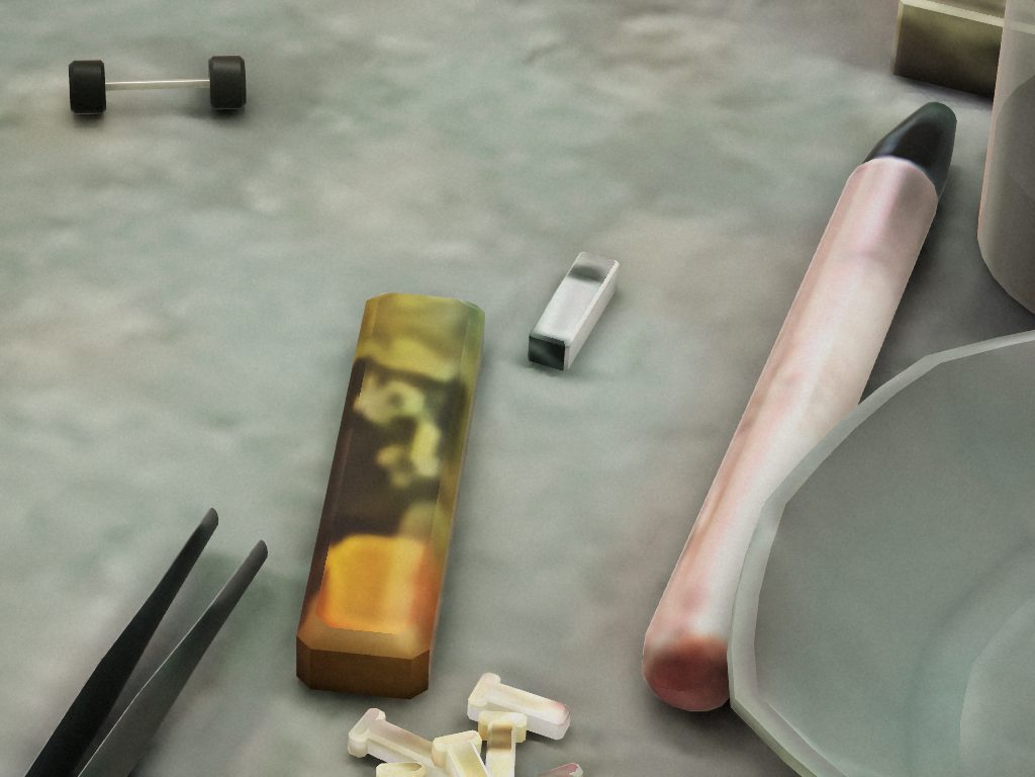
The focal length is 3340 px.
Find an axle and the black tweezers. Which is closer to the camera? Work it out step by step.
Axle: at (226, 95), depth ≈ 54.4 cm
Black tweezers: at (78, 716), depth ≈ 43.5 cm
Comparison: 43.5 < 54.4
Closer to the camera: black tweezers
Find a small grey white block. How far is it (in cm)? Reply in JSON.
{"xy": [585, 275], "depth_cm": 51.3}
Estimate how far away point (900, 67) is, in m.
0.564
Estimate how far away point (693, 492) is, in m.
0.485
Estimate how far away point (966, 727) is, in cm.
44.8
